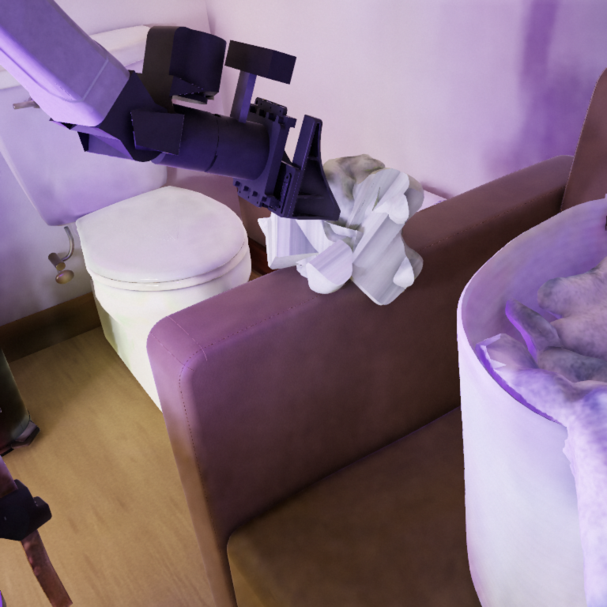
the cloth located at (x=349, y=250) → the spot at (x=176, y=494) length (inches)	37.3
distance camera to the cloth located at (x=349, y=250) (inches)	29.2
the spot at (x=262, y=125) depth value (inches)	27.0
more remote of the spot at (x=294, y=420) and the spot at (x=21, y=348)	spot at (x=21, y=348)
